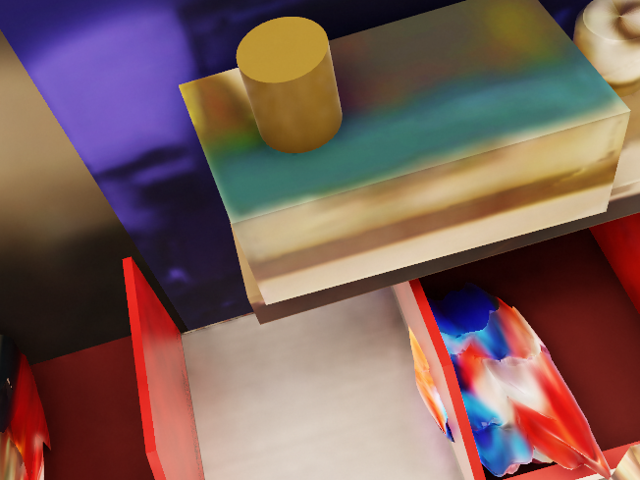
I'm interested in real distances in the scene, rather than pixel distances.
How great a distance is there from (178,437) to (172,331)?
0.214 ft

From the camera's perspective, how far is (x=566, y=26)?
0.293 metres

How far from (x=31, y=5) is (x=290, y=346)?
8.32 inches

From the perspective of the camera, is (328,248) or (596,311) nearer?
(328,248)

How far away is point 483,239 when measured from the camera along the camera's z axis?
0.261 meters

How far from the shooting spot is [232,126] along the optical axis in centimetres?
24.4

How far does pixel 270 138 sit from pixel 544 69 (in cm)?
8.4

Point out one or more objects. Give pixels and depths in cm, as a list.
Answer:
- mustard-yellow cylinder (277,66): 21.2 cm
- rectangular box (419,146): 22.8 cm

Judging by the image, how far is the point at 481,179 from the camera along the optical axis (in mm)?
233

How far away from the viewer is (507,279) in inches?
14.70

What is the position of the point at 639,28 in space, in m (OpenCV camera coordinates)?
(0.107, -0.071, 0.271)

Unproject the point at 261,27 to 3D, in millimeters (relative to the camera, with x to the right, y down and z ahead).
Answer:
(-17, -61, 222)

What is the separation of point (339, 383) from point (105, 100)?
177mm

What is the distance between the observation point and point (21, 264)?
1.054 ft

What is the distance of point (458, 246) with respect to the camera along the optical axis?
261 millimetres

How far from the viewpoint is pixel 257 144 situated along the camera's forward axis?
0.781ft

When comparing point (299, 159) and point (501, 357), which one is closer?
point (299, 159)
